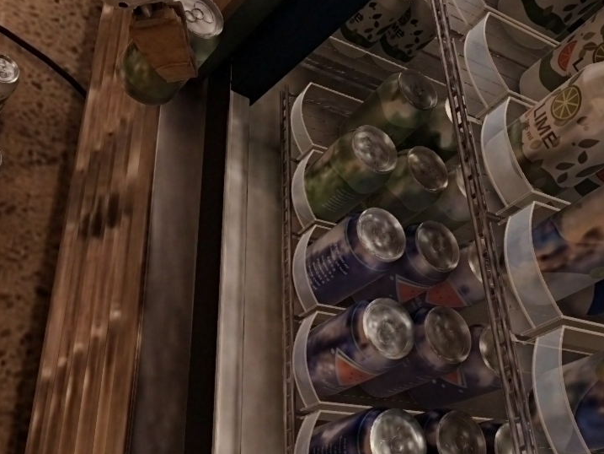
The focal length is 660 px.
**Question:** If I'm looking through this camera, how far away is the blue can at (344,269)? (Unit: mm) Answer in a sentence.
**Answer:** In this image, the depth of the blue can at (344,269) is roughly 619 mm.

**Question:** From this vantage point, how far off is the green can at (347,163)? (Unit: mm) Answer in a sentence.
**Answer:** The range from the camera to the green can at (347,163) is 647 mm.

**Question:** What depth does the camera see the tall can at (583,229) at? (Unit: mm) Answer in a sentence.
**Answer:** Seen from the camera, the tall can at (583,229) lies at a depth of 408 mm.

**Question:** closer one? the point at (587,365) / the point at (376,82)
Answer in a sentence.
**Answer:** Depth-wise, of the point at (587,365) and the point at (376,82), the nearer is the point at (587,365).

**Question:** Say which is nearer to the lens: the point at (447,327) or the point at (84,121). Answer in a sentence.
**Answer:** In the comparison between the point at (447,327) and the point at (84,121), the closer to the camera is the point at (447,327).

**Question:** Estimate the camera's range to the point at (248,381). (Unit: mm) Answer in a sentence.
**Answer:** The photo places the point at (248,381) at a depth of 685 mm.

